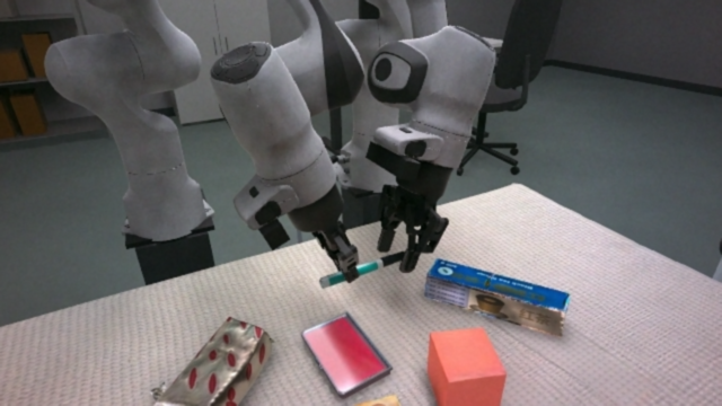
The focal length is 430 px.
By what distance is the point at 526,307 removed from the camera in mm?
628

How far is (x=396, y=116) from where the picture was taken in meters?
1.009

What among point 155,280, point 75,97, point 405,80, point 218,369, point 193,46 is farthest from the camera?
point 155,280

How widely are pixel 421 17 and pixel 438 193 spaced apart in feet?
0.993

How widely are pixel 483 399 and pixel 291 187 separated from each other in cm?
33.5

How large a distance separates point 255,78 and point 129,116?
17.65 inches

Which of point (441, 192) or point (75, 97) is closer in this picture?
point (441, 192)

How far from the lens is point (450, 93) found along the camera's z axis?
21.85 inches

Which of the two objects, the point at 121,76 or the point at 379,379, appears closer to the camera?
the point at 379,379

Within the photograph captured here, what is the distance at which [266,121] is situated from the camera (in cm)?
44.4

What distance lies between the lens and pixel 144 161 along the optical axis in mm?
805

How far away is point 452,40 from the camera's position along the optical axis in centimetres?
55.0

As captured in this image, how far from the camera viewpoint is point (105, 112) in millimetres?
742

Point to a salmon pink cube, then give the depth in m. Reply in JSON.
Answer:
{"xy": [482, 373], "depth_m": 0.489}

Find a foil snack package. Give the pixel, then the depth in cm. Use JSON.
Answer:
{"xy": [221, 360], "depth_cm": 54.4}

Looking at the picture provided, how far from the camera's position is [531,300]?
625 millimetres

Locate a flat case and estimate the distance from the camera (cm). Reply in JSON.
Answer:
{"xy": [335, 356], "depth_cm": 58.0}

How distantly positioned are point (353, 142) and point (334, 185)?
0.526 meters

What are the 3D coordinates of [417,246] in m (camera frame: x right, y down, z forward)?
(0.081, 0.062, 0.610)

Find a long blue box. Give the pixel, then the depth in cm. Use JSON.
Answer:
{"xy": [542, 305], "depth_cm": 61.6}

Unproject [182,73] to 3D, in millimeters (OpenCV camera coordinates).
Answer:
(-333, -241, 798)
